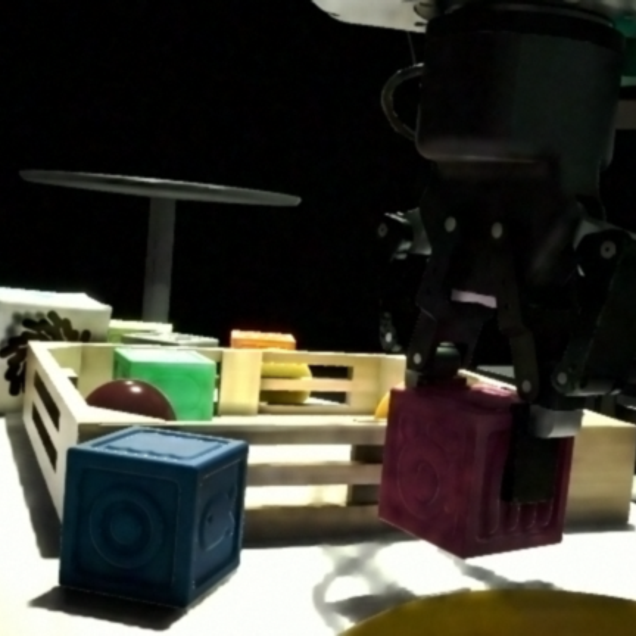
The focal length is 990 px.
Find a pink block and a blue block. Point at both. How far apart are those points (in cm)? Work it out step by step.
Pink block: at (426, 476), depth ≈ 36.9 cm
Blue block: at (170, 518), depth ≈ 36.5 cm
Offset in the image plane ≈ 9.6 cm
Depth offset = 36.9 - 36.5 = 0.4 cm
Distance = √(offset in the image plane² + depth offset²) = √(9.6² + 0.4²) = 9.6 cm
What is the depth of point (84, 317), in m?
0.694
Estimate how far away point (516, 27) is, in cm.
33.7
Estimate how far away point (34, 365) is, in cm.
61.5
